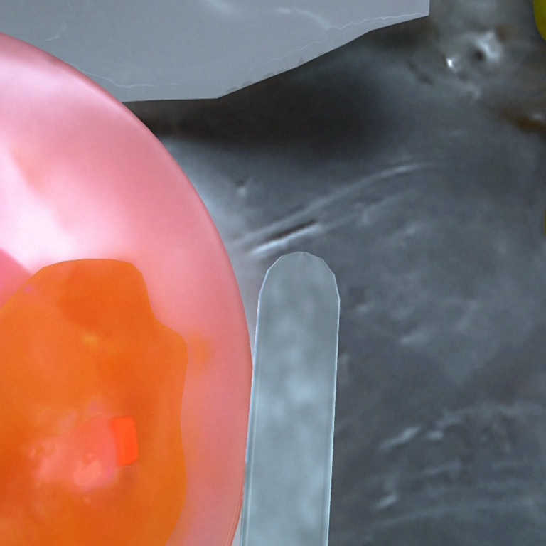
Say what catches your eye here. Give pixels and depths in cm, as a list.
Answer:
- small spatula [293,307]: 11.7 cm

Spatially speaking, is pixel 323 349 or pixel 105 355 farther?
pixel 105 355

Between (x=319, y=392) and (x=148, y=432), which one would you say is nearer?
(x=319, y=392)

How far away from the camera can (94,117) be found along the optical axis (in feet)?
0.563

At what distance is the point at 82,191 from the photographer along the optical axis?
18.0cm

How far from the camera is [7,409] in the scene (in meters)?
0.184

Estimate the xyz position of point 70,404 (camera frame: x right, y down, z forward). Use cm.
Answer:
(-6.1, 3.9, 18.3)

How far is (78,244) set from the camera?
0.185 meters

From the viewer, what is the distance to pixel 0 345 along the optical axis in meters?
0.189

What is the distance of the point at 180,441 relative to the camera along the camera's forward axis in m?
0.157

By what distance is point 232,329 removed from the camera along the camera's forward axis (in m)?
0.155

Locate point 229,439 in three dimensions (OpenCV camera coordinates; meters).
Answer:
(-0.010, 0.040, 0.149)

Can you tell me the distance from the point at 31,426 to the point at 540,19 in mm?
218

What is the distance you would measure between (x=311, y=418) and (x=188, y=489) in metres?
0.055

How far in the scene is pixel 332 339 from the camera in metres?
0.115

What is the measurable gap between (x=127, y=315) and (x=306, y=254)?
0.245 ft

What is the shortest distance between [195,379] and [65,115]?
8.4cm

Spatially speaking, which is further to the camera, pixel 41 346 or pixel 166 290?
pixel 41 346
